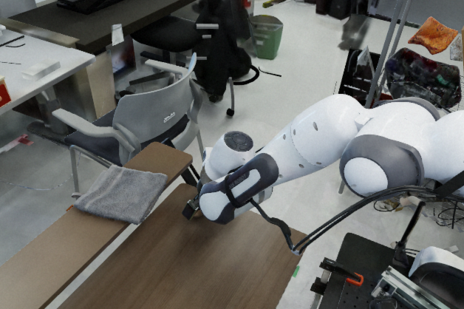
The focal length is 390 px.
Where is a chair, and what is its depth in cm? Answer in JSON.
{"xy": [151, 112], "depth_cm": 157.3}
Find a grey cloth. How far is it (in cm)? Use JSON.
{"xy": [128, 205], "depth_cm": 97.7}
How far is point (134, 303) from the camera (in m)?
0.94
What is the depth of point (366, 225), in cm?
217.6
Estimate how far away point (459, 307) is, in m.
0.88
